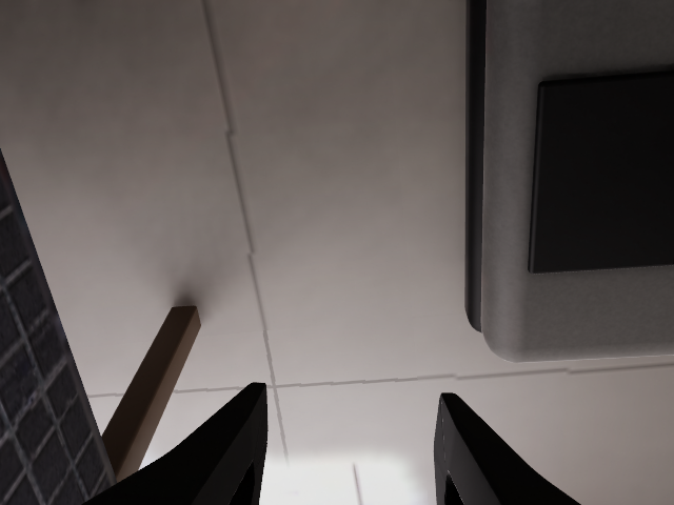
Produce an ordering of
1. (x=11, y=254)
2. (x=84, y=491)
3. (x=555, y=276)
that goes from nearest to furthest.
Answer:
(x=11, y=254) → (x=84, y=491) → (x=555, y=276)

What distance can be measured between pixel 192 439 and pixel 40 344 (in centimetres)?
37.8

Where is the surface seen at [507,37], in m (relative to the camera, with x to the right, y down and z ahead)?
(0.155, -0.196, 0.540)

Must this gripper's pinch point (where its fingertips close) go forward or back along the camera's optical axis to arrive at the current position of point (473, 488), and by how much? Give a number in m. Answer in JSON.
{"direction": "back", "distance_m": 0.033}

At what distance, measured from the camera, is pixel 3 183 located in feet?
1.25

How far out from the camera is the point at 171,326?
0.84m

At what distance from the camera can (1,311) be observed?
37.2cm

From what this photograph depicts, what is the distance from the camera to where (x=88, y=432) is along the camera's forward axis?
1.536 feet

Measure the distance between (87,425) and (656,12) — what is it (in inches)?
23.15

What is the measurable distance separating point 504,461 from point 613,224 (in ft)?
1.90

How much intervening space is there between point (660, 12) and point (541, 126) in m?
0.13

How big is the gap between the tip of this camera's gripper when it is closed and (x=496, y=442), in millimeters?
35

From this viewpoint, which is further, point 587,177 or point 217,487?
point 587,177

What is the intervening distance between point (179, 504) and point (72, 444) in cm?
43.4

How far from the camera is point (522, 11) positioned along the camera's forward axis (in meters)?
0.52

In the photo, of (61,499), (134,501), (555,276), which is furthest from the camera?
(555,276)

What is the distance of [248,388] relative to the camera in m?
0.11

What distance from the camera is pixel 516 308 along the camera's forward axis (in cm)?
65.3

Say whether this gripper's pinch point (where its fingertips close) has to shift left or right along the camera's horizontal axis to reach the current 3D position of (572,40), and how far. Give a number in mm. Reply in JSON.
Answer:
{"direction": "right", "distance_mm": 206}

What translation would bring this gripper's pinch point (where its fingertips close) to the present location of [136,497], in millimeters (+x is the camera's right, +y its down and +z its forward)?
(-25, -4, -48)

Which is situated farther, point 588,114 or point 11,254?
point 588,114

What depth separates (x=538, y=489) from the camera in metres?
0.07

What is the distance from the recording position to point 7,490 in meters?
0.37

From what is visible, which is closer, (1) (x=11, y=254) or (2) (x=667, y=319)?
(1) (x=11, y=254)

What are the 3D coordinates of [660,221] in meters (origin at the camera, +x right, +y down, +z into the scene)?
(0.323, -0.031, 0.593)

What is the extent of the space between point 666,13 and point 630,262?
0.24m

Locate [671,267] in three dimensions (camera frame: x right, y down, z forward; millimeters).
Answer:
(351, 16, 623)
